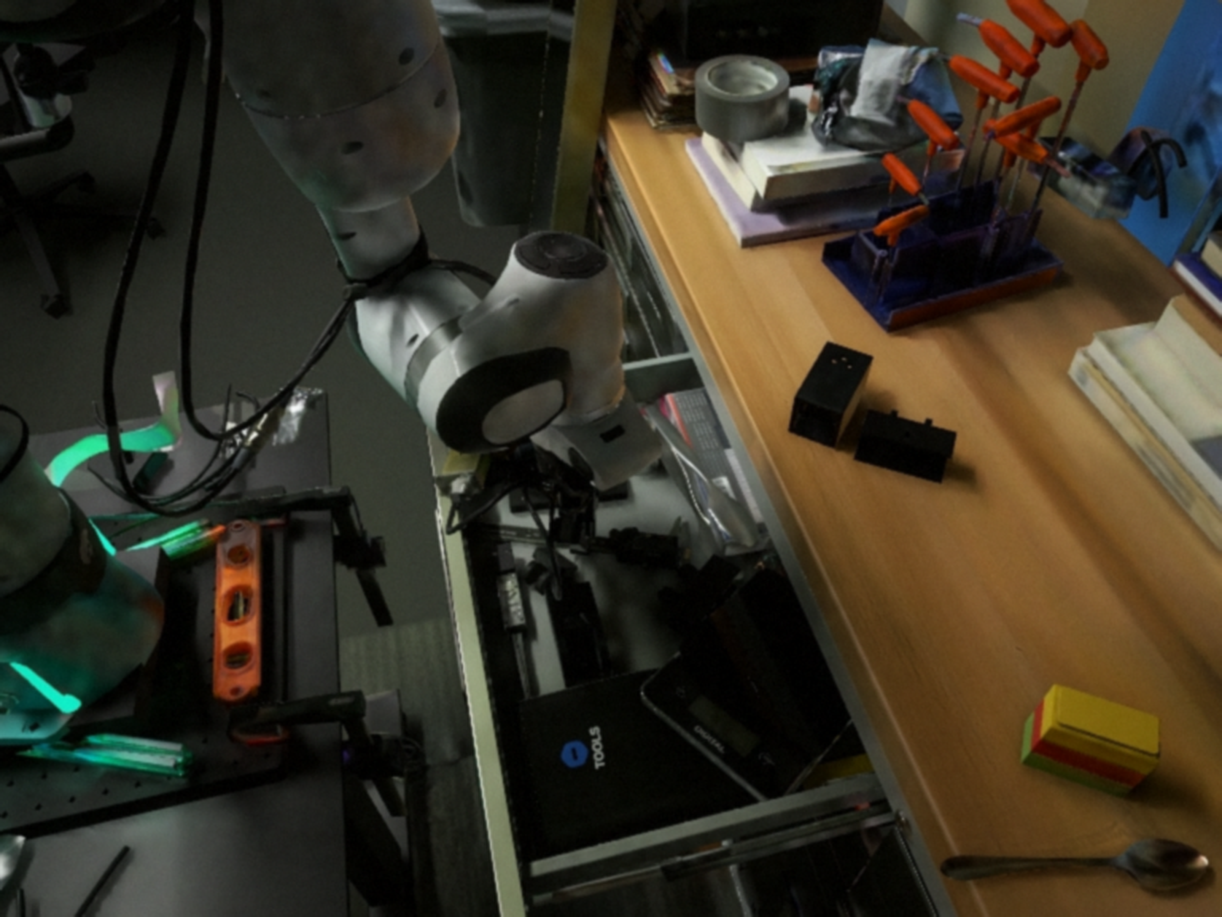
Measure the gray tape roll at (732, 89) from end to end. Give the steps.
Real size: about 10.2 cm
Opposite edges: (695, 98), (788, 98)
Apparent size = 788 - 695 = 93 px
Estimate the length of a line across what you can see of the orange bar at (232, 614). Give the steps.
Real size: about 4.2 cm
Opposite edges: (215, 614), (262, 616)
Apparent size = sqrt((262 - 215)^2 + (616 - 614)^2) = 47 px
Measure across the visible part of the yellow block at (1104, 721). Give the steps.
Real size: about 3.6 cm
Opposite edges: (1093, 756), (1111, 702)
Apparent size = sqrt((1111 - 1093)^2 + (756 - 702)^2) = 57 px
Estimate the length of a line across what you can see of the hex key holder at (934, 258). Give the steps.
Real size: about 20.6 cm
Opposite edges: (846, 288), (1038, 224)
Apparent size = sqrt((1038 - 846)^2 + (288 - 224)^2) = 202 px
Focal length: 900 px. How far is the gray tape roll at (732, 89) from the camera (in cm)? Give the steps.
Distance from the camera = focal length * real size / apparent size = 900 * 10.2 / 93 = 98.7 cm
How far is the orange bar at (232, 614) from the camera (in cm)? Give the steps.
Distance from the camera = focal length * real size / apparent size = 900 * 4.2 / 47 = 80.4 cm
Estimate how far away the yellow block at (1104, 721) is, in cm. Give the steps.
Distance from the camera = focal length * real size / apparent size = 900 * 3.6 / 57 = 56.8 cm
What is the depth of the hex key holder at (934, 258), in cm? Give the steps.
Distance from the camera = focal length * real size / apparent size = 900 * 20.6 / 202 = 91.8 cm
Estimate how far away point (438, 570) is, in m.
1.848
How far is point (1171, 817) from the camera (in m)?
0.588
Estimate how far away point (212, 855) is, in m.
0.704
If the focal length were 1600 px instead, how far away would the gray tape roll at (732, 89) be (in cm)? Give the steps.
Distance from the camera = focal length * real size / apparent size = 1600 * 10.2 / 93 = 175.5 cm
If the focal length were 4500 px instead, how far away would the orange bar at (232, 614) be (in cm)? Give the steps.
Distance from the camera = focal length * real size / apparent size = 4500 * 4.2 / 47 = 402.1 cm
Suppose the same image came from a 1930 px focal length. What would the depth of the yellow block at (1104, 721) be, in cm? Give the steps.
Distance from the camera = focal length * real size / apparent size = 1930 * 3.6 / 57 = 121.9 cm
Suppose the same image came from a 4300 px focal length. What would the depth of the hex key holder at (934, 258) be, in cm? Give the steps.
Distance from the camera = focal length * real size / apparent size = 4300 * 20.6 / 202 = 438.5 cm
